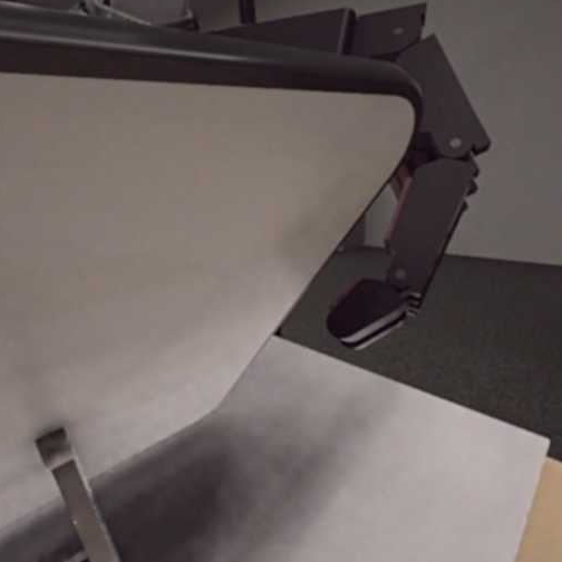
Seen from the camera, the white stand @ (59,456) lies at a depth of twelve centimetres.
Looking through the camera, point (395,135) is about ten centimetres away.
Looking through the camera, point (42,364) is about eight centimetres away.
Between point (456,495) and point (110,423), the one closer to the camera is point (110,423).
From the viewpoint of this photo, point (209,418) is thirty-two centimetres away.
The camera's distance to point (156,394) comes out to sixteen centimetres.
The depth at point (436,125) is fifteen centimetres.
